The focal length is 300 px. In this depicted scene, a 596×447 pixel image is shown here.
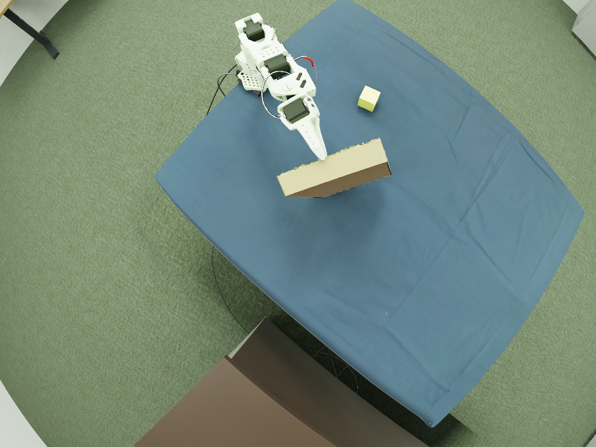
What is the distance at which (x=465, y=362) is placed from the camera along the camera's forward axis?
633 mm

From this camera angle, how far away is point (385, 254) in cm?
67.3

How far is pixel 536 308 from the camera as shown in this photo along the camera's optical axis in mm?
1297

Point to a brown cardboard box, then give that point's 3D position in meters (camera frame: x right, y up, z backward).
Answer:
(328, 172), at (0.045, 0.075, -0.439)

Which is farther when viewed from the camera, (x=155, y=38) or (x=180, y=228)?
(x=155, y=38)

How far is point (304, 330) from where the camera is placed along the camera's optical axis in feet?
4.538

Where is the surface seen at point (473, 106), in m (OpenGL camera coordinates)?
(0.476, 0.317, -0.688)

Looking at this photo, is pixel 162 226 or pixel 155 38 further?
pixel 155 38

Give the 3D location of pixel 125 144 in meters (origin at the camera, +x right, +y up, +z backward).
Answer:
(-1.010, 0.465, -1.540)

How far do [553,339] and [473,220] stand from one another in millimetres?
1426

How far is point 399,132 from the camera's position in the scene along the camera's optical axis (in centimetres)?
69.5

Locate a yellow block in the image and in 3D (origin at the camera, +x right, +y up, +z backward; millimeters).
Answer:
(372, 98), at (176, 297, -666)

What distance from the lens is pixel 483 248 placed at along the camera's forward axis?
65.6 centimetres

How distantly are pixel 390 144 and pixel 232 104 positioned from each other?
412 mm

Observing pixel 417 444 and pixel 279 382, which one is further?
pixel 417 444

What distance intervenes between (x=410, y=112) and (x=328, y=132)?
0.221 metres

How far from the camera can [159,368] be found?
141.3cm

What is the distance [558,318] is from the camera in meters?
1.276

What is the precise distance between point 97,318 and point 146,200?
30.62 inches
